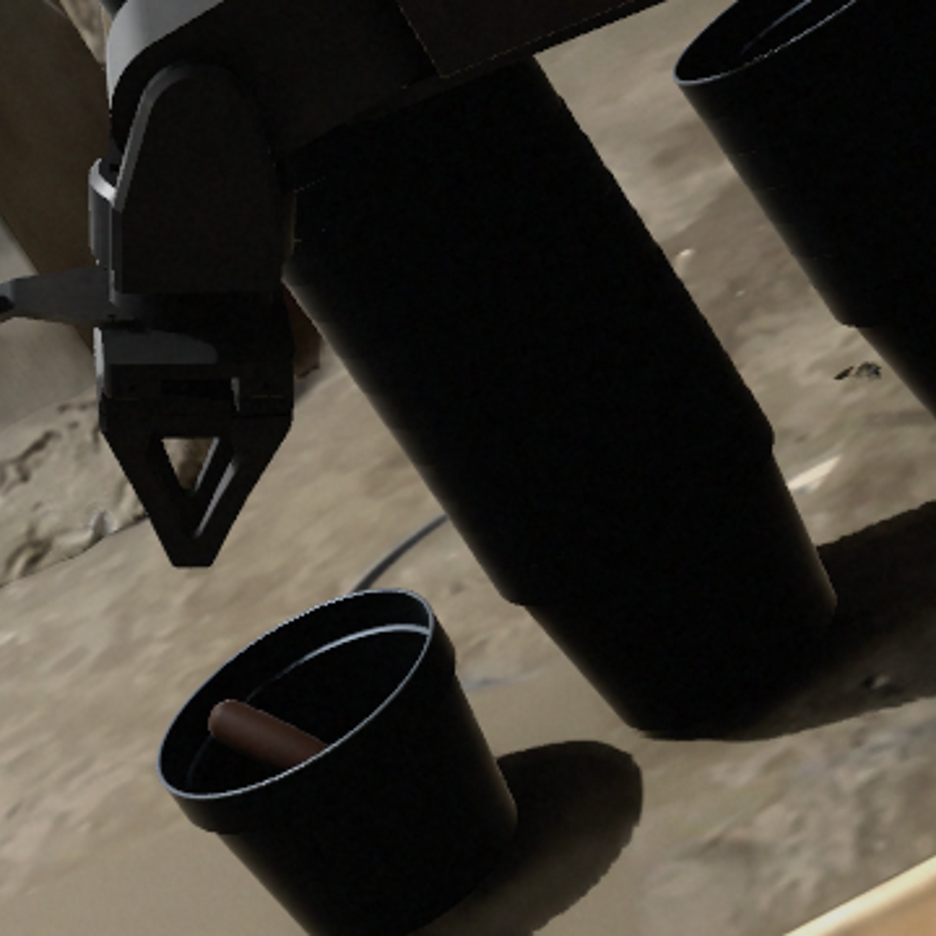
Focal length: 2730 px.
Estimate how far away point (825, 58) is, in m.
1.169
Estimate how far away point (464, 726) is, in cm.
119.3
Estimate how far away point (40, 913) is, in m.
1.405
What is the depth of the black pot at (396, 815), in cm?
119.9
